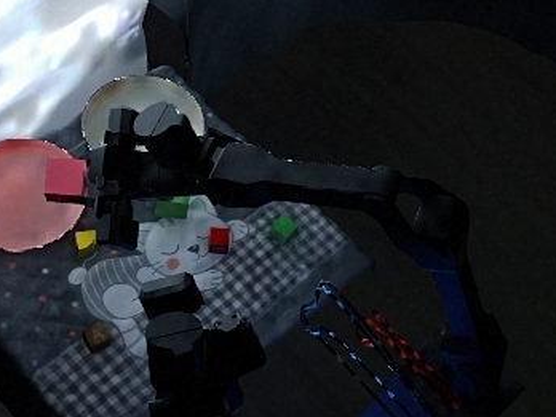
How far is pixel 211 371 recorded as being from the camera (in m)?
0.975

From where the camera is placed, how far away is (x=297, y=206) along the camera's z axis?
4.684ft

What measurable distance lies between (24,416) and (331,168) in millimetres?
613

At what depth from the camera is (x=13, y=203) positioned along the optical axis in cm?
134.0

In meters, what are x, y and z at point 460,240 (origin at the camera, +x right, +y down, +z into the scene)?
(0.208, 0.036, 1.024)

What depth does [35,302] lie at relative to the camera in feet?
4.161

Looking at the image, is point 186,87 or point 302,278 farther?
point 186,87

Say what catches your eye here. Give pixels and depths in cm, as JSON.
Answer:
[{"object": "red cube", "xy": [61, 182], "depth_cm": 117.3}, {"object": "red wire", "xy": [390, 329], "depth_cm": 96.8}]

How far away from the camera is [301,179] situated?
40.88 inches

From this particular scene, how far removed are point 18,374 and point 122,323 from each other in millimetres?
157

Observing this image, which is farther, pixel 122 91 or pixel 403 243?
pixel 122 91

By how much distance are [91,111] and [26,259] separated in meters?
0.279

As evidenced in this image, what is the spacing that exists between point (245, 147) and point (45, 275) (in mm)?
404

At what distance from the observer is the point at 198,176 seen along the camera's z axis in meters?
1.059

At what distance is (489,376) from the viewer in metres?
1.210

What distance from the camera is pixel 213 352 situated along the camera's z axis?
0.968 metres

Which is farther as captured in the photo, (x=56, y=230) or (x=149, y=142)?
(x=56, y=230)

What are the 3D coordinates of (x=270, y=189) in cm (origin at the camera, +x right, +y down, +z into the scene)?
(-0.9, -2.3, 105.7)
